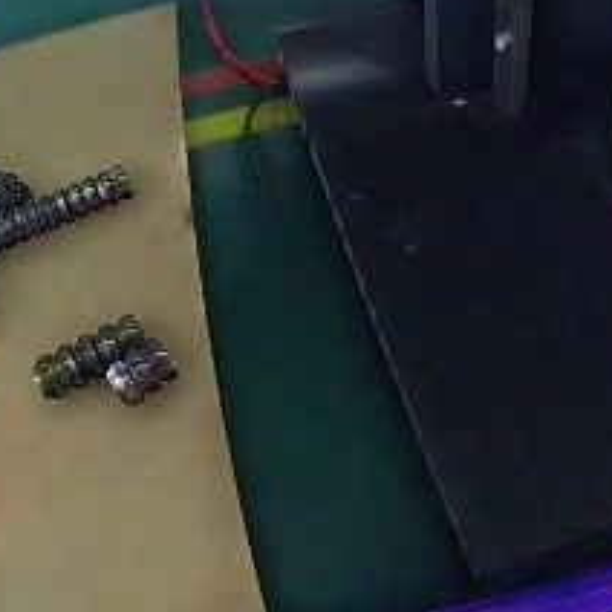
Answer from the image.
Can you tell how far the black press at column 480, row 163 is from the camera?
A: 9.6 centimeters B: 75.4 centimeters C: 19.0 centimeters D: 37.9 centimeters
=> C
Along the viewing direction, how far away is the point at column 471, row 125?
A: 10.7 centimeters B: 20.2 centimeters
=> B
Distance from camera: which is greater, the point at column 258, row 102 or the point at column 373, row 203?
A: the point at column 373, row 203 B: the point at column 258, row 102
=> B
